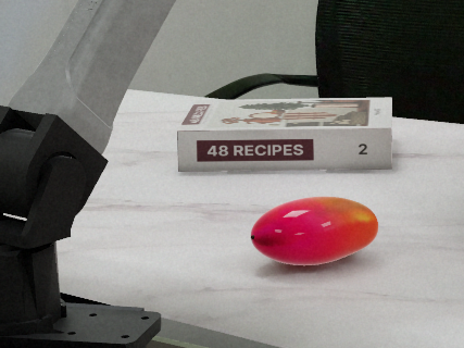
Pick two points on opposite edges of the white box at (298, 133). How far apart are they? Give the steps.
Real size: about 21.5 cm
Edges: (177, 135), (392, 133)
Size in pixels = sqrt((392 - 177)^2 + (135 - 133)^2) = 215 px
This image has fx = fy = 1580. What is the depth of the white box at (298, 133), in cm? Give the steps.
Distance from the camera = focal length * real size / size in pixels = 1580 * 21.5 / 215 = 158.0 cm
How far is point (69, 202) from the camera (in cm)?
110.8
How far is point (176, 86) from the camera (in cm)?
296.6
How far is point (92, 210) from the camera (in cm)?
146.1
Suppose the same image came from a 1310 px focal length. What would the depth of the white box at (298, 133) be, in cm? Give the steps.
Distance from the camera = focal length * real size / size in pixels = 1310 * 21.5 / 215 = 131.0 cm
